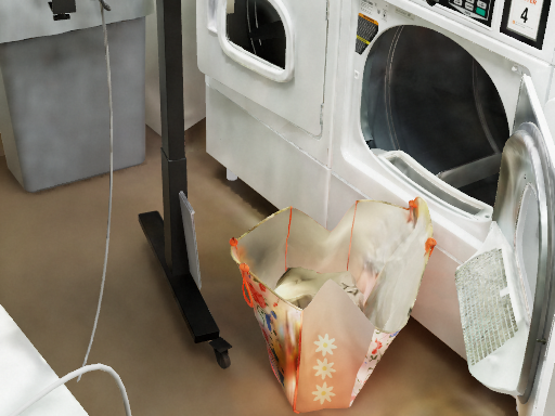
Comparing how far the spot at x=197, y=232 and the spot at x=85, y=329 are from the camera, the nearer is the spot at x=85, y=329.
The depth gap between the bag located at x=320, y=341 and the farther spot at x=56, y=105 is 0.76 m.
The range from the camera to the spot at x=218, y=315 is 2.68 m.
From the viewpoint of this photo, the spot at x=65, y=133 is 3.16 m away.
